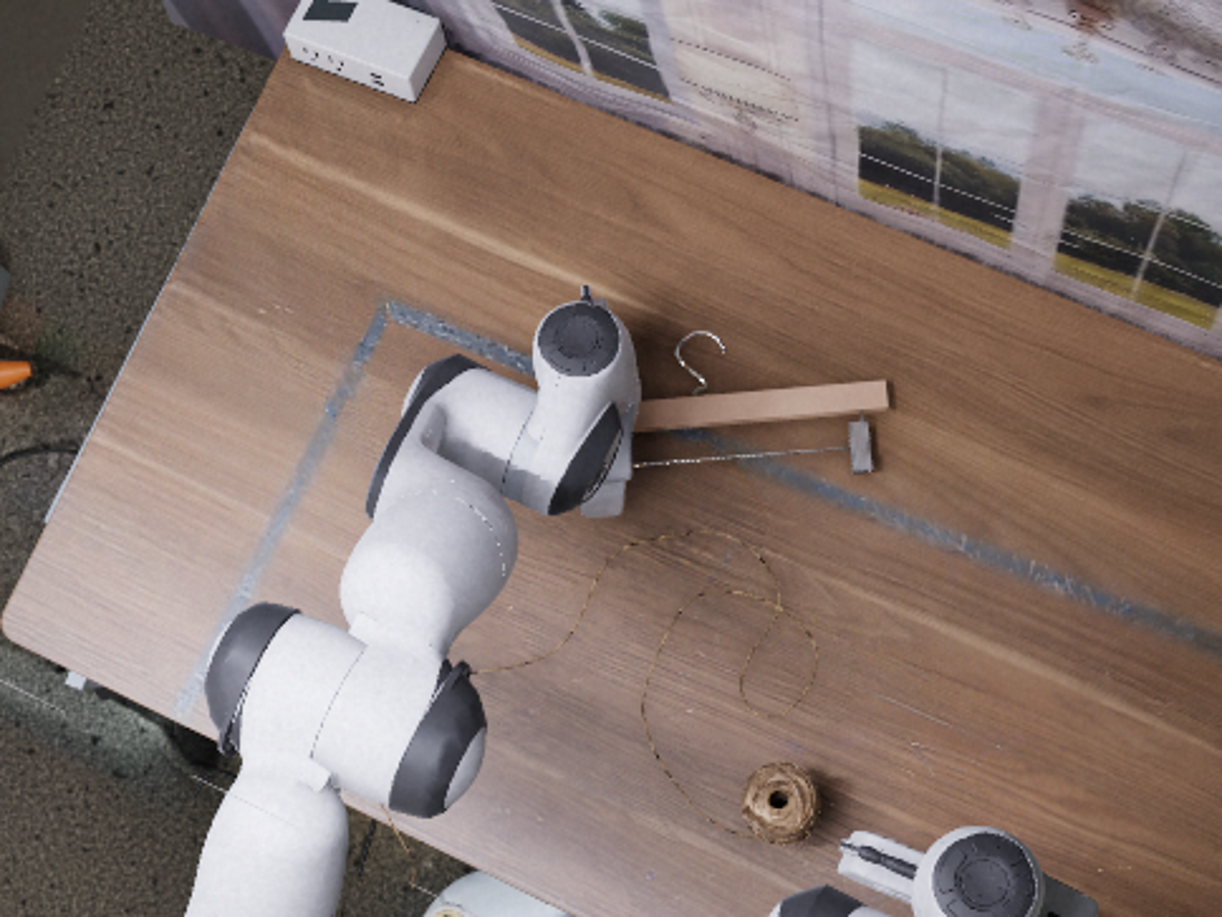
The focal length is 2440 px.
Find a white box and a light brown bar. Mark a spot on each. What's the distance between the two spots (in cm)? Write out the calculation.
White box: at (412, 49), depth ≈ 242.3 cm
Light brown bar: at (786, 407), depth ≈ 232.3 cm
Difference across the image ≈ 50.7 cm
Depth difference = 242.3 − 232.3 = 10.0 cm
Total distance = √(difference across the image² + depth difference²) = √(50.7² + 10.0²) = 51.7 cm
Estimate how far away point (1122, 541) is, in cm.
226.4
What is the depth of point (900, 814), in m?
2.260
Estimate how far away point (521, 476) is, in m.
2.082
